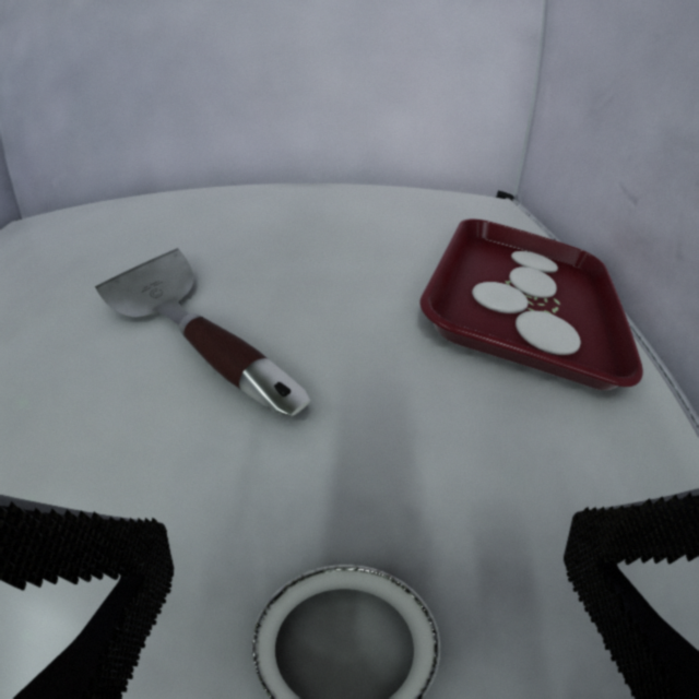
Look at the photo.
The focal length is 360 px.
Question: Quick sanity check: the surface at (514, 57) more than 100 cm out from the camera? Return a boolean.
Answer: False

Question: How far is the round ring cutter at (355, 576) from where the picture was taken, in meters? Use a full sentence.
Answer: The estimated depth of the round ring cutter at (355, 576) from the camera is 0.112 m.

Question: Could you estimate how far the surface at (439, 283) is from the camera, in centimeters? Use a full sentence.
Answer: The surface at (439, 283) has a depth from the camera of 27.9 cm.

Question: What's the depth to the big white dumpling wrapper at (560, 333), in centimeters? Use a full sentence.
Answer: The z-distance from the camera to the big white dumpling wrapper at (560, 333) is 25.6 cm.

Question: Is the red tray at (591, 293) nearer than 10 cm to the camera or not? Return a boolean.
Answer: False

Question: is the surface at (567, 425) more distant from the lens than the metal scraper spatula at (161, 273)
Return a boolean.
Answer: False

